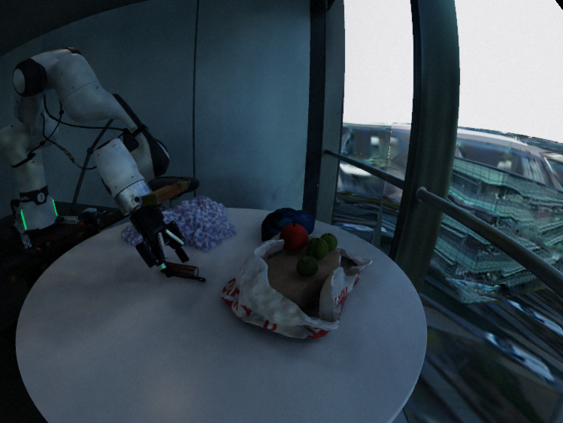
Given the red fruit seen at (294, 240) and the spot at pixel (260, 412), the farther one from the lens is the red fruit seen at (294, 240).
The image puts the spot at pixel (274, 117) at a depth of 85.9 in.
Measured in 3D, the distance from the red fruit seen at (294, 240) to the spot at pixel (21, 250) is 35.4 in.
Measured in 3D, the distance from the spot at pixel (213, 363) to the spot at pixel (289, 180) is 81.8 in.
